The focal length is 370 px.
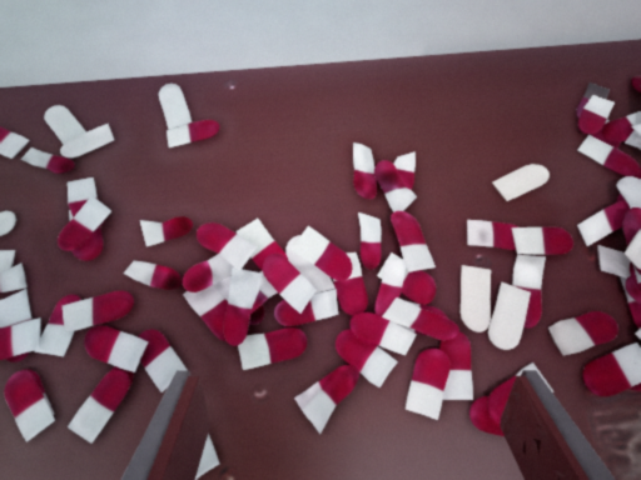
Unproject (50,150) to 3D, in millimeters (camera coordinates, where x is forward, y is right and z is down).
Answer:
(356, -259, -86)

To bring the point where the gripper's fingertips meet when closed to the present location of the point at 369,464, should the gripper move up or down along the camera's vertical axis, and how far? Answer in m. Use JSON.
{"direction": "down", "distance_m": 0.113}

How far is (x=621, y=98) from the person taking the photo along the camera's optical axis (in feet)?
1.184

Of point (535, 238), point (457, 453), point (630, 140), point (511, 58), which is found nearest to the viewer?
point (457, 453)

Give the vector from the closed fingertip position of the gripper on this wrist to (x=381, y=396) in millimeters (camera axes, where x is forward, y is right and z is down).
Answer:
(171, 35, 71)

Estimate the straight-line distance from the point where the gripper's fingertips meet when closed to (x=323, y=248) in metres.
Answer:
0.207

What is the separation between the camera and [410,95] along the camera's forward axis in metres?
0.368

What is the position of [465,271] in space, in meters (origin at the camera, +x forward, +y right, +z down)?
(0.302, 0.118, 0.026)

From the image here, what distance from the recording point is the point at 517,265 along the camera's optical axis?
30.3 cm

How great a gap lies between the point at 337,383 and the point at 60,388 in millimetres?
211

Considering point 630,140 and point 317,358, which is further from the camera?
point 630,140

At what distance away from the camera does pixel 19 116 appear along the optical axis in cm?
37.1

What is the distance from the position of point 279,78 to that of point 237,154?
97 mm

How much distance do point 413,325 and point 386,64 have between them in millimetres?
266

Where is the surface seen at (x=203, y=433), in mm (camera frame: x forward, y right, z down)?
(103, -32, 54)

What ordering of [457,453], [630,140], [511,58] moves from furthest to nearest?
1. [511,58]
2. [630,140]
3. [457,453]

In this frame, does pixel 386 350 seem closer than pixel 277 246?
Yes

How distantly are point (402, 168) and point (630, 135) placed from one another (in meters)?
0.212

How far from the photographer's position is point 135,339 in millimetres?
287

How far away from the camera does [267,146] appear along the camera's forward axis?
35.2cm

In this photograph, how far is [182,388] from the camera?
0.095 m

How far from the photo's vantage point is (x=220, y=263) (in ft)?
1.006

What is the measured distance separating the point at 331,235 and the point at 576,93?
28.3cm

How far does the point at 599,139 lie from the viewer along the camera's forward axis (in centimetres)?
34.2

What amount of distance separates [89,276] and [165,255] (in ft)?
0.213

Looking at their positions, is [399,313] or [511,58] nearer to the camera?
[399,313]

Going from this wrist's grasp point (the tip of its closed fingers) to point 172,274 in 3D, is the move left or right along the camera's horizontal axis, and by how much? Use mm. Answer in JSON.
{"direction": "left", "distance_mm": 132}
